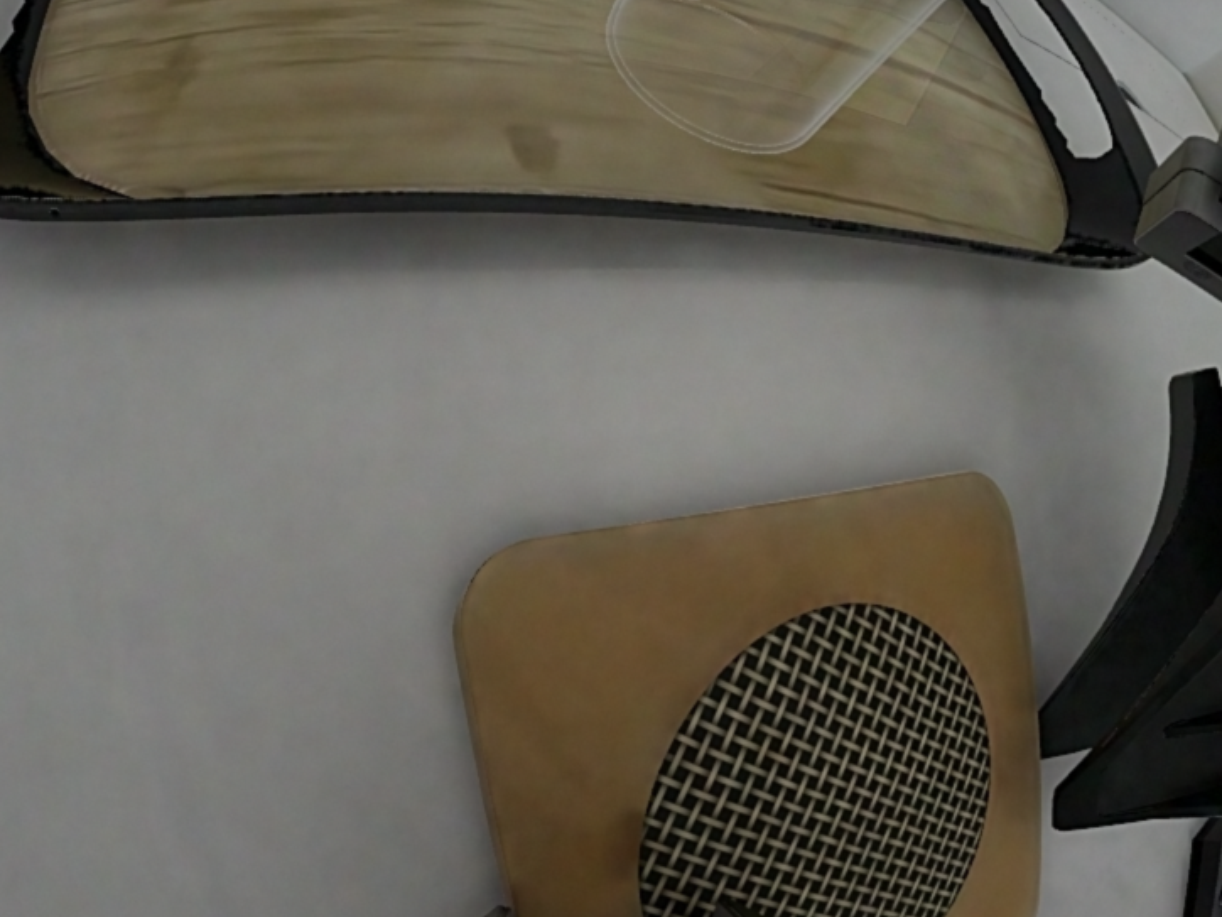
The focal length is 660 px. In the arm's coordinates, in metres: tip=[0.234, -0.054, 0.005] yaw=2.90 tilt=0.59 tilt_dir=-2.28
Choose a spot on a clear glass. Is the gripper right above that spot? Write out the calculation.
Clear glass: pixel (745, 34)
Where the gripper would land: (601, 886)
Gap right in the image ≈ 0.021 m
Gap up in the image ≈ 0.168 m
Image right, in the arm's axes = (cos(yaw), sin(yaw)) = (cos(2.90), sin(2.90)) = (-0.971, 0.239)
Image up, in the arm's axes = (-sin(yaw), cos(yaw)) = (-0.239, -0.971)
Move = gap right × image right + gap up × image up = 0.021 × (-0.971, 0.239) + 0.168 × (-0.239, -0.971) = (-0.061, -0.158) m
New position = tip + move = (0.234, -0.054) + (-0.061, -0.158) = (0.173, -0.212) m
Distance to move = √((-0.061)² + (-0.158)²) = 0.169 m
Lined up (within 0.02 m)? 0.169 ≥ 0.02, so no
